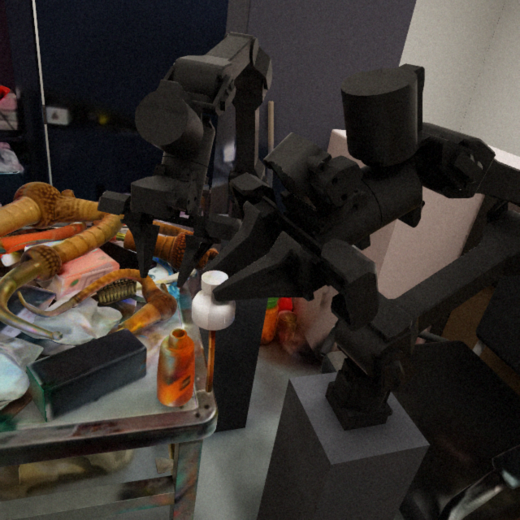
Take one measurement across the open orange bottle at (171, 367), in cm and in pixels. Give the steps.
Actual size: about 4.4 cm
Edges: (157, 367), (194, 368)
Size in the image = sqrt((194 - 157)^2 + (368 - 367)^2) = 37 px
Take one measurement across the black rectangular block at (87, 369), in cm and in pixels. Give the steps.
Actual size: about 7.1 cm
Edges: (76, 346), (100, 397)
Size in the image = sqrt((100 - 76)^2 + (397 - 346)^2) = 56 px
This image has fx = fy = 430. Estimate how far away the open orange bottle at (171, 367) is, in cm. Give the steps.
Depth = focal length * actual size / size in the image = 430 * 4.4 / 37 = 51.1 cm
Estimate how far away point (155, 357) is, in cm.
61.2
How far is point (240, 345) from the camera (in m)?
1.152
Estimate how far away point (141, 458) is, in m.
1.190
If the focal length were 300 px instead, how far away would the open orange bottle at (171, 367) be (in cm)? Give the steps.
Depth = focal length * actual size / size in the image = 300 * 4.4 / 37 = 35.7 cm
